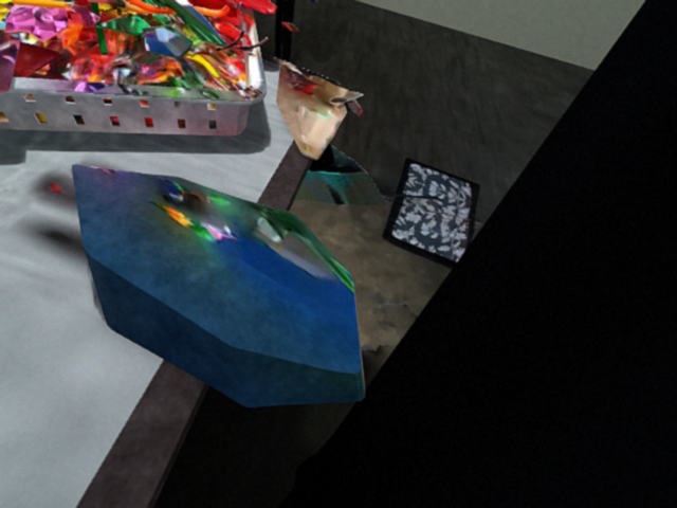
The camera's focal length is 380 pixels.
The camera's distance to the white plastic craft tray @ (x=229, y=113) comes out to 46.5 centimeters.
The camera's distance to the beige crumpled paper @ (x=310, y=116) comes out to 55.1 centimeters.
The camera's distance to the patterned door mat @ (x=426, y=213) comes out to 144.5 centimeters.
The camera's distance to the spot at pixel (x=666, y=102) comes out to 12.3 centimeters.
